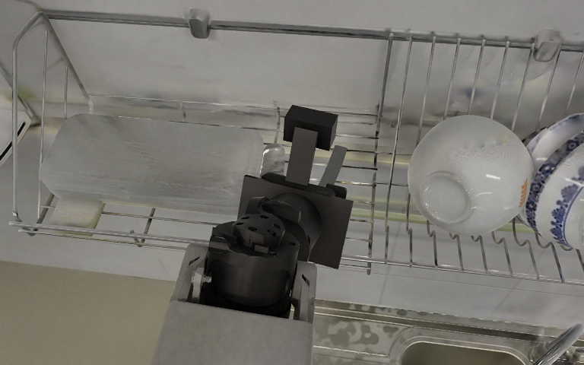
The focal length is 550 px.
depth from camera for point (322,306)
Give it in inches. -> 50.7
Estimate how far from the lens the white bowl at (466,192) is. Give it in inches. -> 22.1
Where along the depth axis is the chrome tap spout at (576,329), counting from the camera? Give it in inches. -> 37.9
